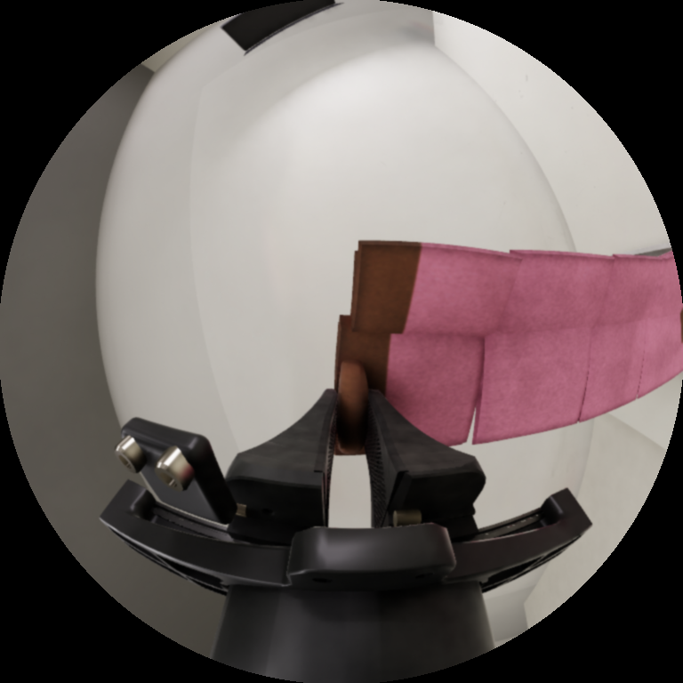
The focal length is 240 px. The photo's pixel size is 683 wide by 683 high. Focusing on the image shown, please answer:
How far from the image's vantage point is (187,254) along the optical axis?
708 millimetres

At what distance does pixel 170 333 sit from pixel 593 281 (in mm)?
1079

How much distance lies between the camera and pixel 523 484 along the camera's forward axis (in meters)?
0.469

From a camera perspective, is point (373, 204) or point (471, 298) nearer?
point (471, 298)

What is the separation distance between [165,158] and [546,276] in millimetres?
1550

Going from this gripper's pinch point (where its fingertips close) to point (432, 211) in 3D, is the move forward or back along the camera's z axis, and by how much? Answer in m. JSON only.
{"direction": "forward", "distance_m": 0.365}

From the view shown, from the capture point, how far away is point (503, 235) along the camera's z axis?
0.436m

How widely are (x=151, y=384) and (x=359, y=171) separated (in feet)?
3.981

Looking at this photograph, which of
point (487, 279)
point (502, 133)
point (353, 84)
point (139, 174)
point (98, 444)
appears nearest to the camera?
point (487, 279)

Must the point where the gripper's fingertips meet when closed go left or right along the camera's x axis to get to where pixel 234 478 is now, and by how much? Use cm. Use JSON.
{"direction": "left", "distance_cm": 2.8}

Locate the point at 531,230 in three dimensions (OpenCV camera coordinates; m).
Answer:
(0.474, -0.276, 0.410)

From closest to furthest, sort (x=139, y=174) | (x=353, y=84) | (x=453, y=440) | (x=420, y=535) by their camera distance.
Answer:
1. (x=420, y=535)
2. (x=453, y=440)
3. (x=353, y=84)
4. (x=139, y=174)

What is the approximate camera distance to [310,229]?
56.9 centimetres

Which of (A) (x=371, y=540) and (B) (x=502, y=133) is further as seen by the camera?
(B) (x=502, y=133)

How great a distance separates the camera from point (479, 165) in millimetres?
422

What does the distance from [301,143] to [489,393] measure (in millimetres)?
801

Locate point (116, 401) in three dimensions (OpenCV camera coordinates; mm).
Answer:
(-1581, 421, 1084)

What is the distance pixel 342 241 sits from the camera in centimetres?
55.0

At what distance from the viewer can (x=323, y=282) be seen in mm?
575

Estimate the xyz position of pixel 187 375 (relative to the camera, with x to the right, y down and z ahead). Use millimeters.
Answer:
(-588, 130, 763)

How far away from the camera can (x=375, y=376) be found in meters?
0.112

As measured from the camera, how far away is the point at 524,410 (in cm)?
10.9

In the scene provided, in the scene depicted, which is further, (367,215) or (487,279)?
(367,215)

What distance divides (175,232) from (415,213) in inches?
35.09

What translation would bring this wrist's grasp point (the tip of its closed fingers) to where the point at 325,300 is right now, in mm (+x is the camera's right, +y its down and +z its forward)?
(-46, -134, 464)

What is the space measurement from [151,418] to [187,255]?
2.816 feet

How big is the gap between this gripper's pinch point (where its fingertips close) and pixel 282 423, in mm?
609
